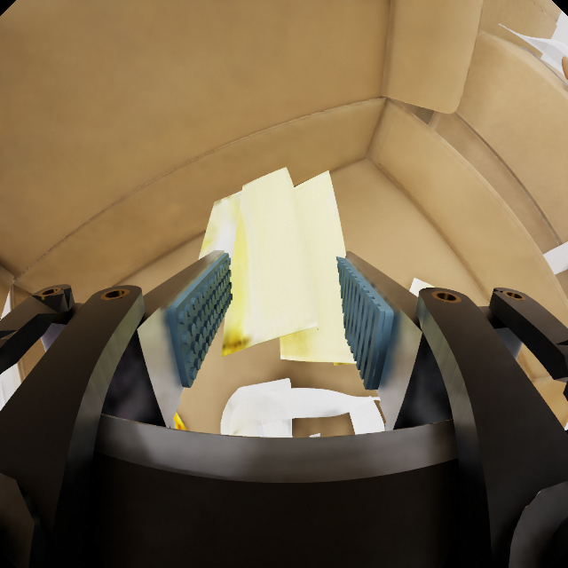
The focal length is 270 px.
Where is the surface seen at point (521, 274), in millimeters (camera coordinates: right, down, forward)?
(202, -8, 166)

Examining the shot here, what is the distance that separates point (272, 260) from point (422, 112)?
328 millimetres

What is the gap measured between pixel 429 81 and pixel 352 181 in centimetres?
13.2

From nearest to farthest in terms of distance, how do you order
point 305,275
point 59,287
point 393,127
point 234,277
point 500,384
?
point 500,384 < point 59,287 < point 305,275 < point 234,277 < point 393,127

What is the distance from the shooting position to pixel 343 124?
0.689ft

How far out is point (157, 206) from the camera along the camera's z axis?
7.09 inches

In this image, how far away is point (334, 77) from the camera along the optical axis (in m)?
0.162

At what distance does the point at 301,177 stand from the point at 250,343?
0.657 feet

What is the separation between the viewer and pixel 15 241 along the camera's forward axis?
116 mm

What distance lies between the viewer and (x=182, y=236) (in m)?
0.227

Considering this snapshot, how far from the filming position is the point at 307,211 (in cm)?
12.7

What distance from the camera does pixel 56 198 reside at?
121 millimetres

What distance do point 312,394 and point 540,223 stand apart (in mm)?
245

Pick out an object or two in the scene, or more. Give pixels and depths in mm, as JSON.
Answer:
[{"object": "folded note", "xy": [260, 317], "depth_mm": 99}]

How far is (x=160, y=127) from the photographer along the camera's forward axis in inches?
5.22

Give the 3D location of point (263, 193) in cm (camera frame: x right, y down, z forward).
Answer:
(-1.1, -4.6, 13.3)

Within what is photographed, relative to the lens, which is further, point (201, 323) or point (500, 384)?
point (201, 323)

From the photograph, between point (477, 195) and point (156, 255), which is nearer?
point (477, 195)
